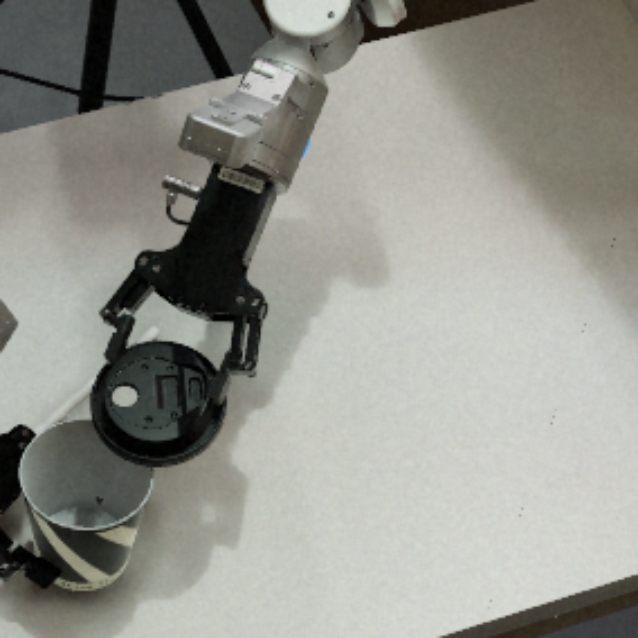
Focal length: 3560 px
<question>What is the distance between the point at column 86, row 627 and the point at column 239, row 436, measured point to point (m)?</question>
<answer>~0.19m</answer>
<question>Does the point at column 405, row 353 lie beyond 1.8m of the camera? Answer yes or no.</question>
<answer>yes</answer>
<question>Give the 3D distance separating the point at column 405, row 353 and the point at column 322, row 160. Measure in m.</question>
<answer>~0.18m</answer>
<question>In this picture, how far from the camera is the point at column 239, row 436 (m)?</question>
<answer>~2.49m</answer>
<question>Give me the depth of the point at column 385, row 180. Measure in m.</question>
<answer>~2.65m</answer>
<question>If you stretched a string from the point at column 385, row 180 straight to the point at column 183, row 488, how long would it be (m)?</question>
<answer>~0.32m</answer>
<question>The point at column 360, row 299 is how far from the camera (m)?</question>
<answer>~2.58m</answer>
